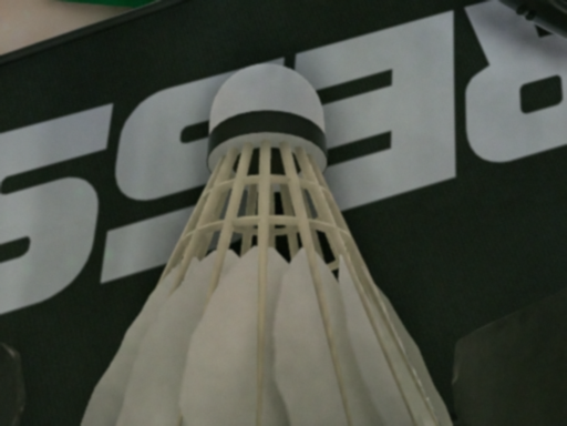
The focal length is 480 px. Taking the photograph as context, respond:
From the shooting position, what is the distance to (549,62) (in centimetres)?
13.1

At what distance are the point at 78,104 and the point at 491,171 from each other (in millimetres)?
110

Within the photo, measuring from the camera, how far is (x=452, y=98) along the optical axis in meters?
0.129

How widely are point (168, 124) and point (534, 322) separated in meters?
0.099

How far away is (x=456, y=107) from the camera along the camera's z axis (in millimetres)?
128

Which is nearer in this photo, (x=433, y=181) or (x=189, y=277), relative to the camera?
(x=189, y=277)

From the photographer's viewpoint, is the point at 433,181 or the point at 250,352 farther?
the point at 433,181

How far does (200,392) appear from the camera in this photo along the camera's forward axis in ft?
0.198

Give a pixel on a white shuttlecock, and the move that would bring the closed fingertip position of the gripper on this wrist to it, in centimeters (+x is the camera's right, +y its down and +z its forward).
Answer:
(343, 372), offset (1.6, 0.2, -1.2)

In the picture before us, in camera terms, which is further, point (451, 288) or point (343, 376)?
point (451, 288)

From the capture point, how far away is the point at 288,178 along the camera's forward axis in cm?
9.0

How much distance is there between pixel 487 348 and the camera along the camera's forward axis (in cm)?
6.7

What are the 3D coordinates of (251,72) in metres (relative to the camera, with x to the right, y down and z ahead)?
(-0.007, -0.030, 0.103)

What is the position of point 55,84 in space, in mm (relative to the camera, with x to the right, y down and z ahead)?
(-61, -34, 128)

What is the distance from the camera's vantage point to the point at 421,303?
11.6cm

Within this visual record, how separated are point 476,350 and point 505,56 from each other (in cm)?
9.3

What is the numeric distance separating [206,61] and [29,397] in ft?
0.309

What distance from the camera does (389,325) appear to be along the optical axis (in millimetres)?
82
